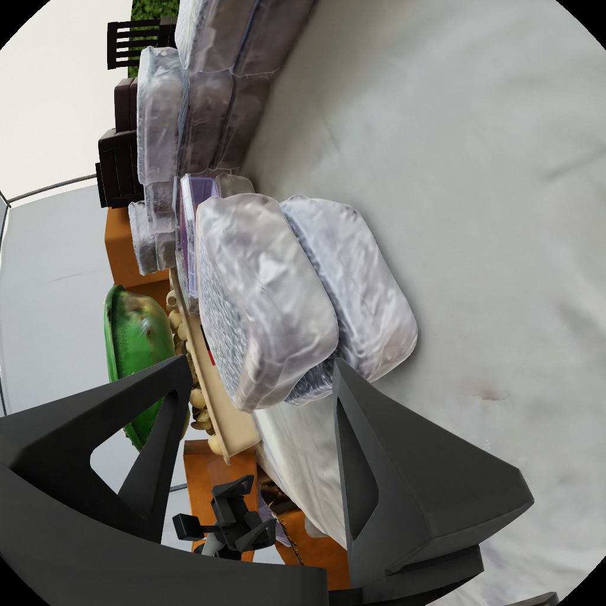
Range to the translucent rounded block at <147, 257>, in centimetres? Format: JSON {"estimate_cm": 43.8}
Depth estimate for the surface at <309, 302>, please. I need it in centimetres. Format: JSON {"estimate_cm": 10.4}
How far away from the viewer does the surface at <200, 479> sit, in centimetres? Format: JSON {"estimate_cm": 56.7}
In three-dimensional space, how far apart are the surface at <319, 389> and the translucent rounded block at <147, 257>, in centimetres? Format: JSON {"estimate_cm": 43.8}
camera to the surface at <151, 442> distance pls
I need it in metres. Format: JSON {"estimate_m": 0.075}
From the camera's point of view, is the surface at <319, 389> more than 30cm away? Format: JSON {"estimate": false}
